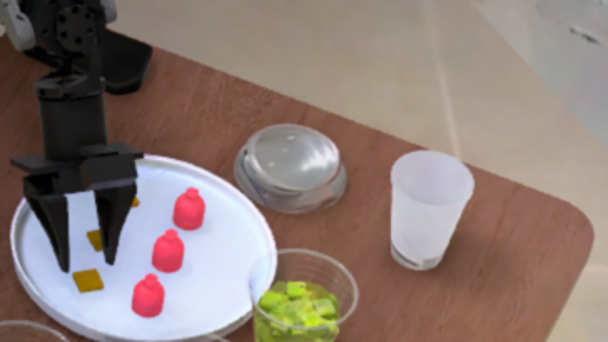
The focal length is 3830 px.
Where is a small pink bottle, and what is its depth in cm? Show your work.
Position in the image: (142, 302)
Edges: (148, 273), (148, 318)
Apparent size = 318 − 273 = 45 px
Physical size ≈ 4.2 cm
Depth = focal length × physical size / apparent size = 3830 × 4.2 / 45 = 357.5 cm
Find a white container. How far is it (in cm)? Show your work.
Position in the image: (416, 192)
Edges: (432, 150), (432, 268)
Apparent size = 268 − 150 = 118 px
Physical size ≈ 11.0 cm
Depth = focal length × physical size / apparent size = 3830 × 11.0 / 118 = 357.0 cm
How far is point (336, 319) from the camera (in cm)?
336.7
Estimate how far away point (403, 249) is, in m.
3.487
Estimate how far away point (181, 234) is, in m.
3.464
